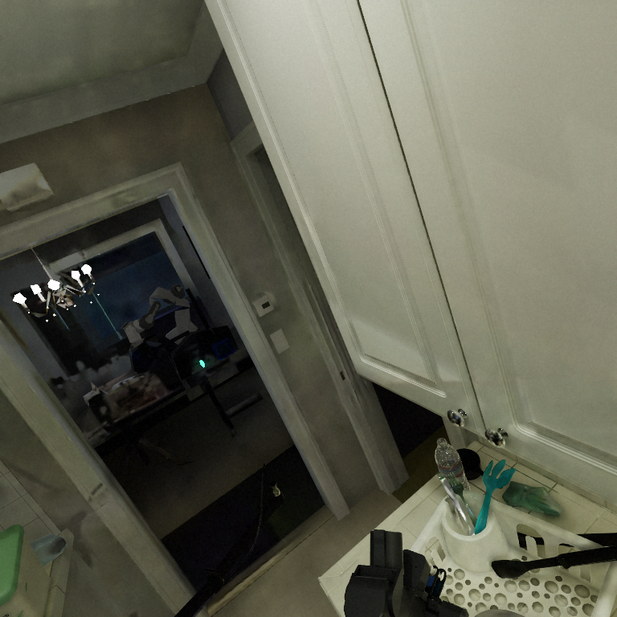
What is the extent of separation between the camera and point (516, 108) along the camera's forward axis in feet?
1.070

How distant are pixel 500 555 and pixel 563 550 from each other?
0.451 ft

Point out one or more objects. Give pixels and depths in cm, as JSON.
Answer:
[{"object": "black long-handled utensil", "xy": [514, 572], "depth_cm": 79.6}, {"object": "teal fork utensil", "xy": [500, 482], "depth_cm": 88.4}, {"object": "white dish rack", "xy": [499, 527], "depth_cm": 86.5}]

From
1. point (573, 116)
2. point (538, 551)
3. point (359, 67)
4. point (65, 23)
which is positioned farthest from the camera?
point (65, 23)

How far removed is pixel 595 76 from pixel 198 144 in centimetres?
162.6

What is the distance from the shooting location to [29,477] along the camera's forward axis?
1.521m

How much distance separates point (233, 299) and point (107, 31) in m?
1.047

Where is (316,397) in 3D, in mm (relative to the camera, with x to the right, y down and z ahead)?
(42, 484, 2072)

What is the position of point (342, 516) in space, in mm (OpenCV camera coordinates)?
(201, 1229, 2241)

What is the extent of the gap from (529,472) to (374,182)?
946 mm

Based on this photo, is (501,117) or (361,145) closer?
(501,117)

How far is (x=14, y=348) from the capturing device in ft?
4.987

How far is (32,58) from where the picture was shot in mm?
1107

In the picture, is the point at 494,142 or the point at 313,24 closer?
the point at 494,142

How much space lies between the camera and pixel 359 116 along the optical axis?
1.614 feet

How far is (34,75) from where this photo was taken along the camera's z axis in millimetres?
1199

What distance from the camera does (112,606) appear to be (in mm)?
1669

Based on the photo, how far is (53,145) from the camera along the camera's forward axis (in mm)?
1420
